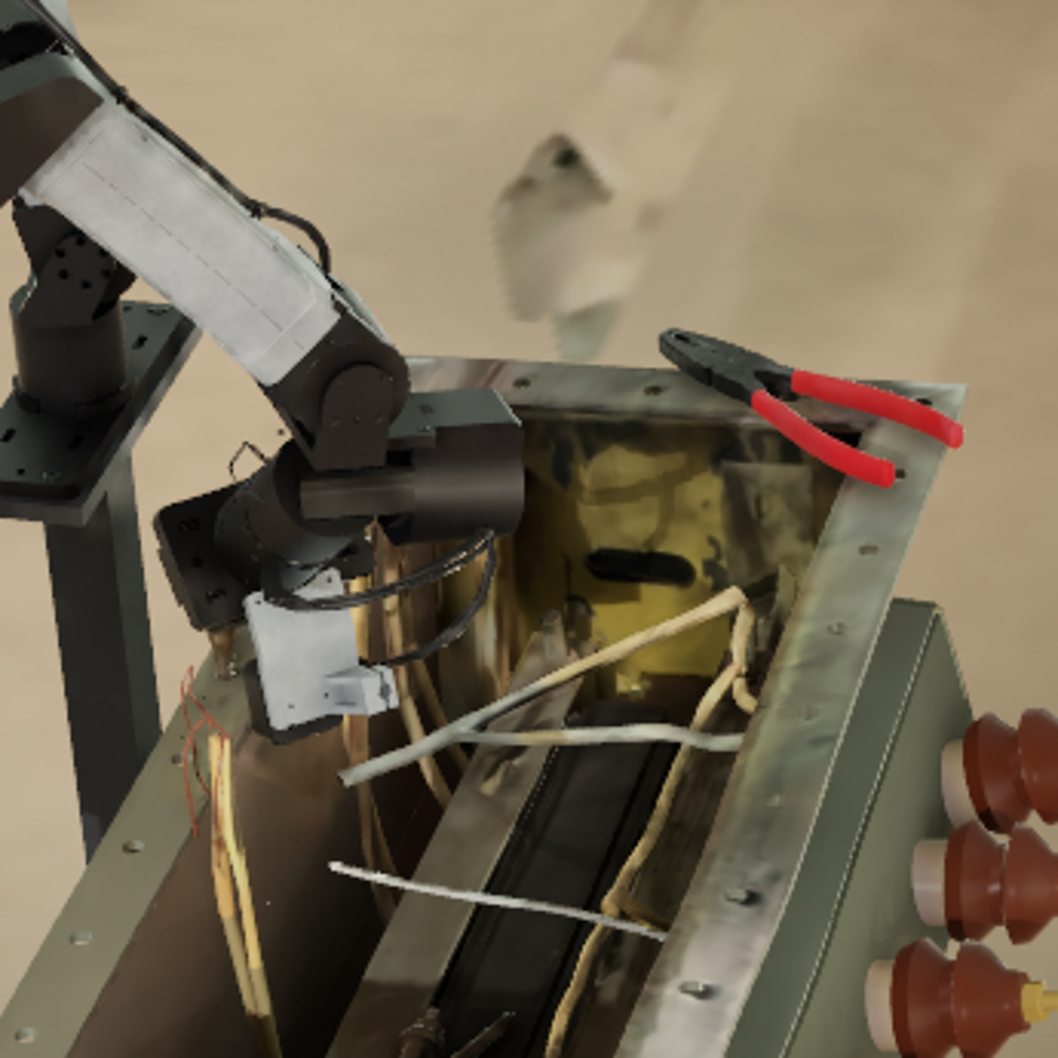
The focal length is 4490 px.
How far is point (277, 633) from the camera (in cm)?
224.6
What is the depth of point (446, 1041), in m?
2.324
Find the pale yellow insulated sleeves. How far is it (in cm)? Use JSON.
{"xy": [249, 979], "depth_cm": 231.3}
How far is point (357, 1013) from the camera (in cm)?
235.8
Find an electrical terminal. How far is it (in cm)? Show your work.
Pixel: (1025, 875)
Edge pixels: (1025, 825), (1025, 943)
Size in pixels = 943 - 825 = 118 px
Actual size ~ 6.1 cm
Depth = focal length * actual size / size in pixels = 4490 * 6.1 / 118 = 232.1 cm
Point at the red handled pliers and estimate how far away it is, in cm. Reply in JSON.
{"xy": [725, 366], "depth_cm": 254.9}
